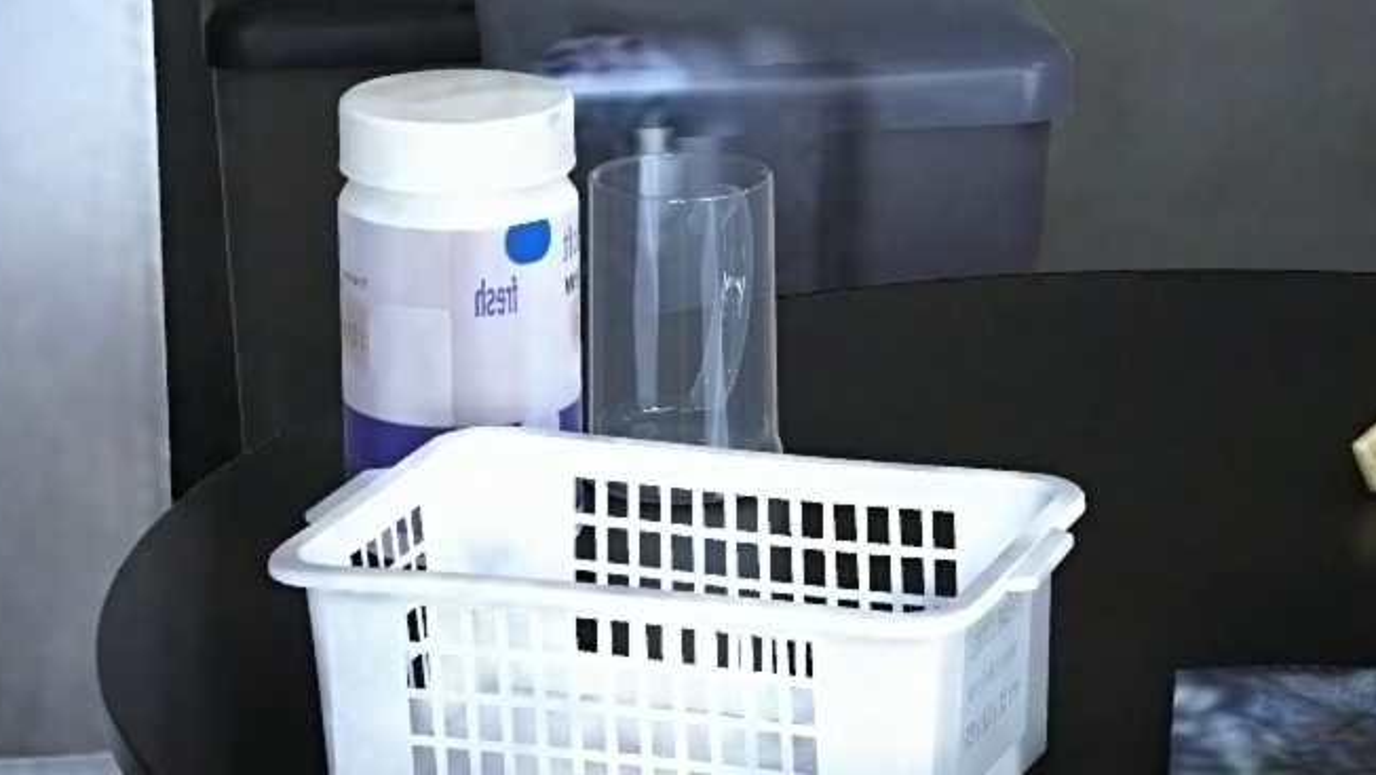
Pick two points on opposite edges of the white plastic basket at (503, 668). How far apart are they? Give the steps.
Actual size: about 29.6 cm
Edges: (308, 600), (1050, 600)
Size in the image = 1050 - 308 = 742 px
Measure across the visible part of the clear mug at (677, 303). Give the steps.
Actual size: about 8.7 cm
Edges: (589, 303), (774, 303)
Size in the image = 774 - 589 = 185 px
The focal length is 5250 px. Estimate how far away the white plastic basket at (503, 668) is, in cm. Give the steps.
Depth = focal length * actual size / size in the image = 5250 * 29.6 / 742 = 209.4 cm
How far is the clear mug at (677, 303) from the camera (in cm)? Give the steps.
Depth = focal length * actual size / size in the image = 5250 * 8.7 / 185 = 246.9 cm
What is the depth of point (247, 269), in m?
4.168
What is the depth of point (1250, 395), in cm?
261.2
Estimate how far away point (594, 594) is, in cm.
200.2
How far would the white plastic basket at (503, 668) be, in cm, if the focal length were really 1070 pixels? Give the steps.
Depth = focal length * actual size / size in the image = 1070 * 29.6 / 742 = 42.7 cm
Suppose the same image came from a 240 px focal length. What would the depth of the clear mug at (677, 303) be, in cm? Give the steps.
Depth = focal length * actual size / size in the image = 240 * 8.7 / 185 = 11.3 cm
